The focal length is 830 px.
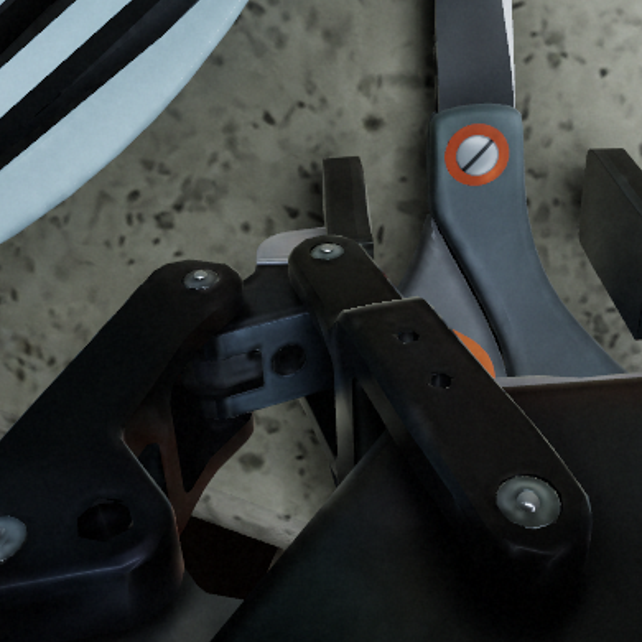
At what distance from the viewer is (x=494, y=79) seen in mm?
158

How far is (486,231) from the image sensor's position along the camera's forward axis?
0.528ft

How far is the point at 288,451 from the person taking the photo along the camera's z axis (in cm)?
19.1

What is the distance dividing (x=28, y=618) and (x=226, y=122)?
0.112 meters

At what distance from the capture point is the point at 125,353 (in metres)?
0.104

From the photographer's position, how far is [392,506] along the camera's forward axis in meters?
0.085

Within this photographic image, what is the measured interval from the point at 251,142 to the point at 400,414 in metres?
0.097

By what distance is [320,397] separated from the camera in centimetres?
13.1

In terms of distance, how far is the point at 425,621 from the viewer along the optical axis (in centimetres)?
7.3

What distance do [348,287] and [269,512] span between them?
0.096m

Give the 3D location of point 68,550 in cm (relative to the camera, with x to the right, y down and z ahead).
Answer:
(-2.3, 2.0, 7.9)

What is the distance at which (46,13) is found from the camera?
0.067 m

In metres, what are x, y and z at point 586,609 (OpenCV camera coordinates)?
(0.023, 0.025, 0.073)

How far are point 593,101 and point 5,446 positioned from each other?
13.0 centimetres

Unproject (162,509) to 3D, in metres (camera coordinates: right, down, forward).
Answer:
(-0.015, 0.018, 0.083)

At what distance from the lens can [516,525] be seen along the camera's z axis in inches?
2.88
